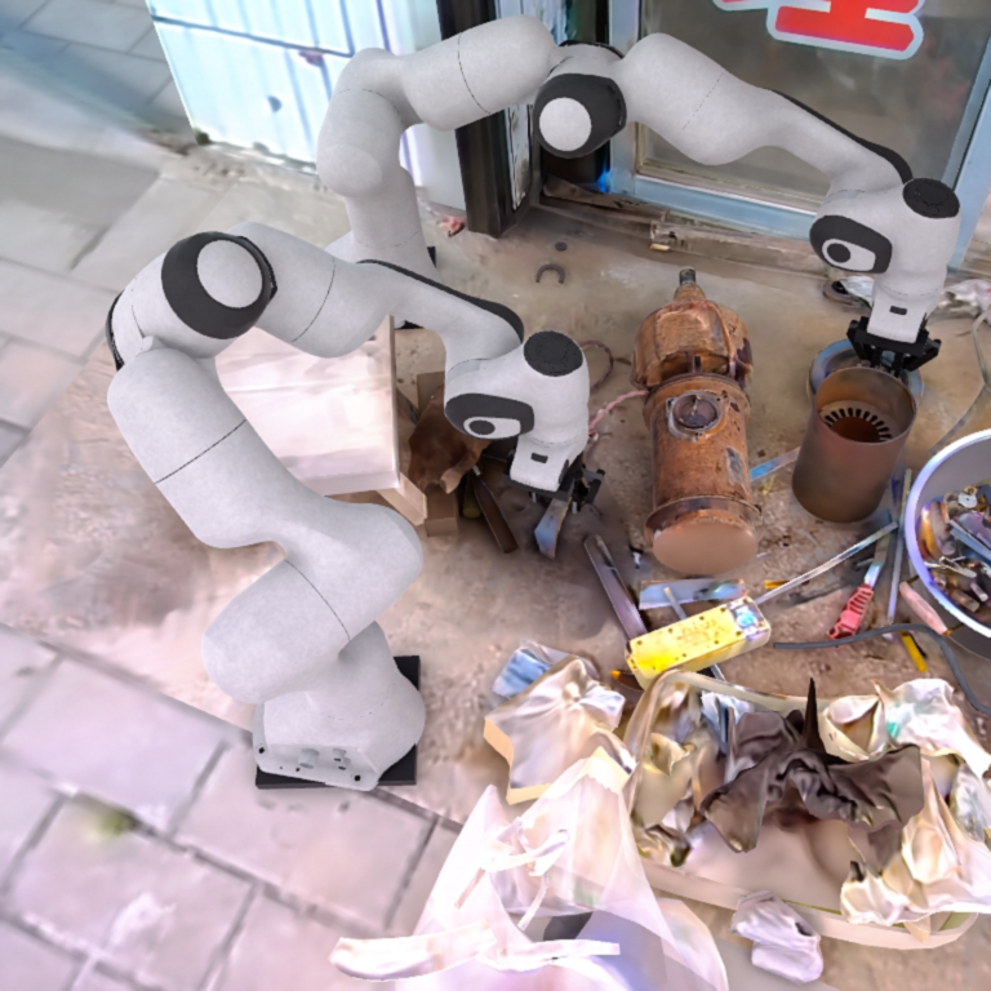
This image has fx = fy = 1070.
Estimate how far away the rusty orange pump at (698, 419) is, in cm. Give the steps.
True span ≈ 14.8 cm
Edge pixels: (645, 423), (749, 416)
Span in pixels = √((749 - 645)² + (423 - 416)²) = 104 px
Depth = focal length × true span / span in pixels = 1070 × 14.8 / 104 = 152.3 cm
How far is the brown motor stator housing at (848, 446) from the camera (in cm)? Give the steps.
True span ≈ 22.3 cm
Edge pixels: (820, 518), (879, 370)
Span in pixels = √((879 - 820)² + (518 - 370)²) = 159 px
Depth = focal length × true span / span in pixels = 1070 × 22.3 / 159 = 150.1 cm
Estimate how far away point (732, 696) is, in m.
1.314
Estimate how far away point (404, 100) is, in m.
1.506
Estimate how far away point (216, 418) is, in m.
1.025
